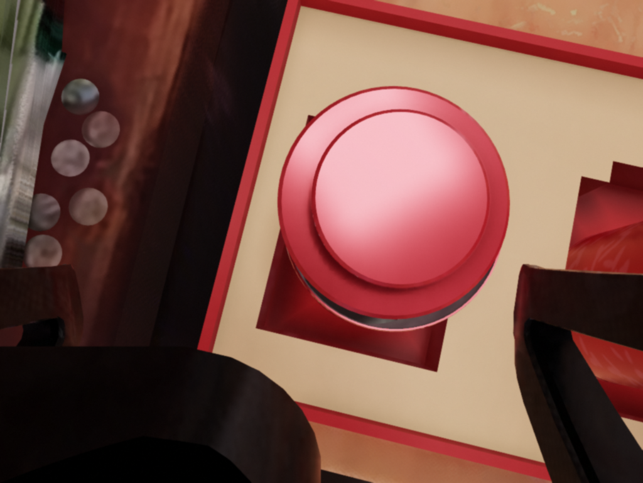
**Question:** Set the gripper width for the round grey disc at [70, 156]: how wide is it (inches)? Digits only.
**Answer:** 1.0

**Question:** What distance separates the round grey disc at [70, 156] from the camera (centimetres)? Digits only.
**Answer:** 34.4

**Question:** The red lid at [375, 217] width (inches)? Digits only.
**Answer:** 3.7

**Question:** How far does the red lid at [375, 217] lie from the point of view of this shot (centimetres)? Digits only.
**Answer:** 20.2

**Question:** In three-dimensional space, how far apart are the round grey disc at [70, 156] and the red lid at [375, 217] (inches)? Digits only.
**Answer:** 9.2

